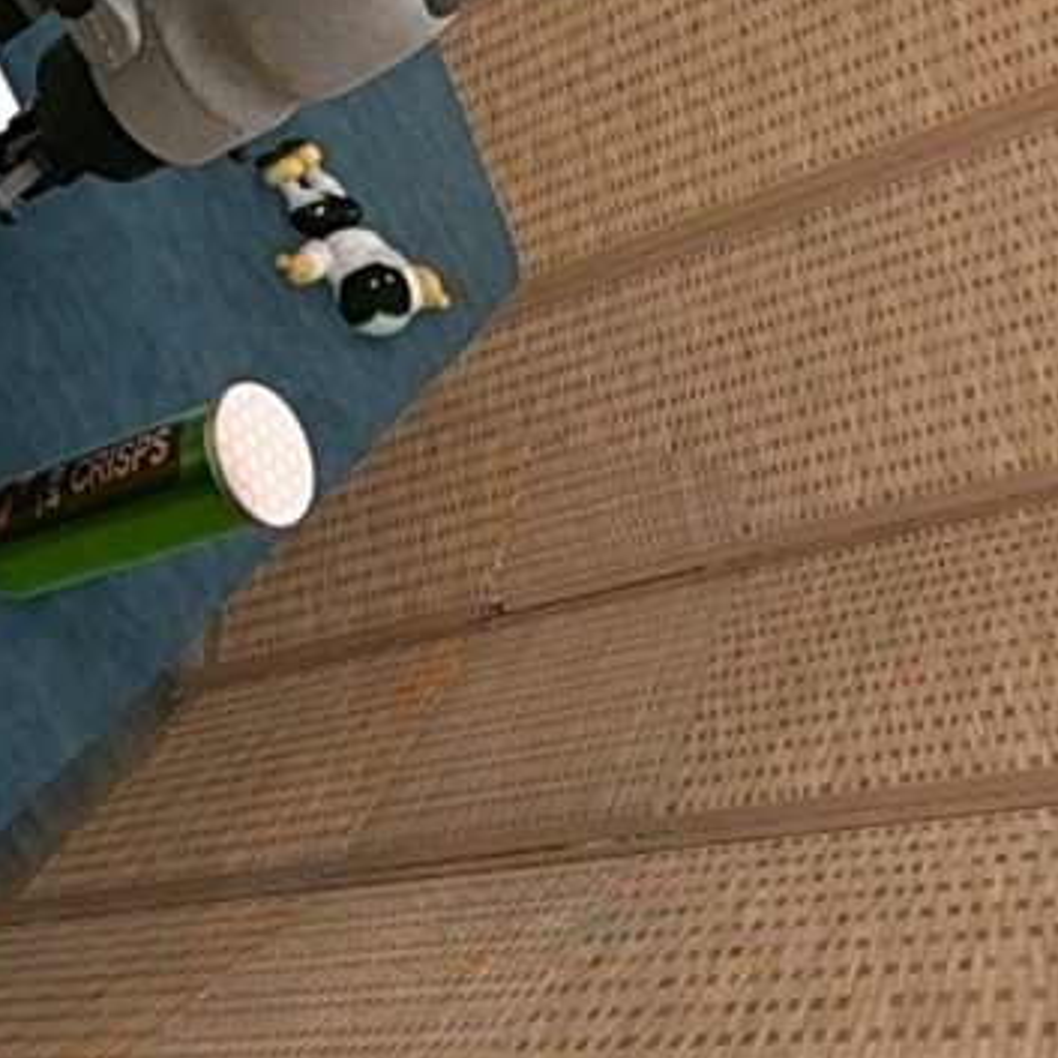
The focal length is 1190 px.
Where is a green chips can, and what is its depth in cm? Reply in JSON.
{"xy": [118, 496], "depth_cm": 63.9}
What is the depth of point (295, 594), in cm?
178.5
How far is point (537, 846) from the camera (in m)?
1.072
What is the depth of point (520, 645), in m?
1.468
